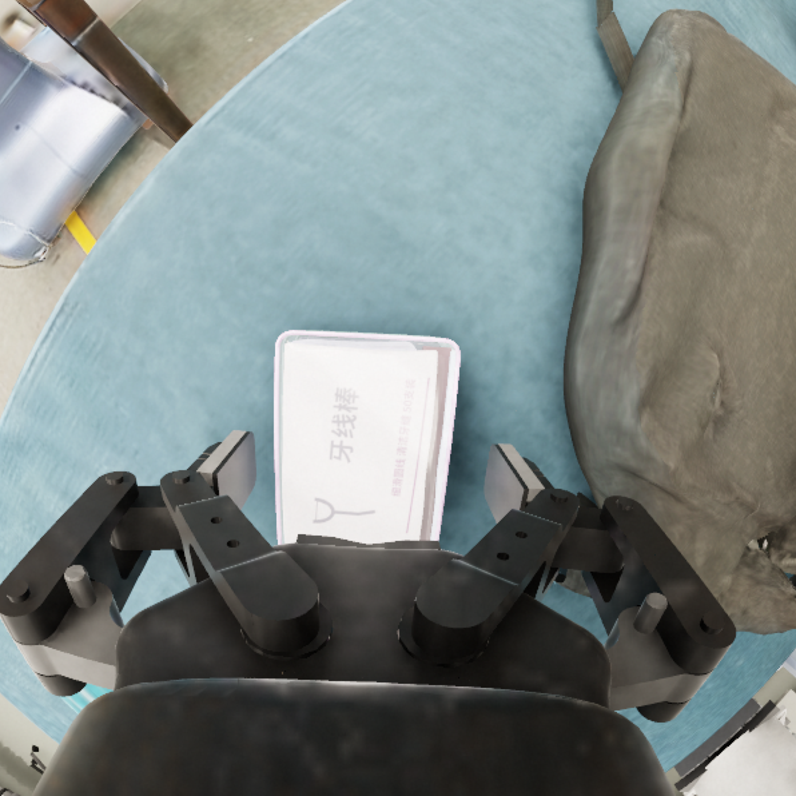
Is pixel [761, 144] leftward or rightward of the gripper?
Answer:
right
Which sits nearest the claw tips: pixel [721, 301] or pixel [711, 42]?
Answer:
pixel [721, 301]
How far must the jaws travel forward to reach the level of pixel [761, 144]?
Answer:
1.2 cm
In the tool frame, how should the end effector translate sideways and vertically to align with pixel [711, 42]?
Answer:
right 17.5 cm, up 20.6 cm
